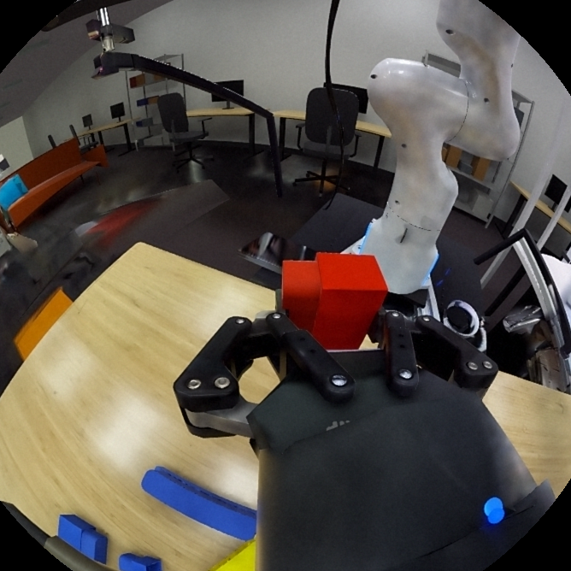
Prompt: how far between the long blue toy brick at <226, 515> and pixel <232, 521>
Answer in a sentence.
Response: The direct distance between the long blue toy brick at <226, 515> and pixel <232, 521> works out to 0.9 cm.

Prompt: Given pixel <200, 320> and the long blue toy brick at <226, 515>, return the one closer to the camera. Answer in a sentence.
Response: Between pixel <200, 320> and the long blue toy brick at <226, 515>, the lens is nearest to the long blue toy brick at <226, 515>.

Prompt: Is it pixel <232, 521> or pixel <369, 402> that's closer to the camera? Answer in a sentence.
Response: Comparing pixel <232, 521> and pixel <369, 402>, the smaller distance from the camera belongs to pixel <369, 402>.

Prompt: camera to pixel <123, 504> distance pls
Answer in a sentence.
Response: The camera is separated from pixel <123, 504> by 15.0 cm.

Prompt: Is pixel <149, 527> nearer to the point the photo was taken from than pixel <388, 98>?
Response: yep

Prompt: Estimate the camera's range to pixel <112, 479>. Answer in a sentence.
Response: The photo places pixel <112, 479> at a depth of 16.8 cm.

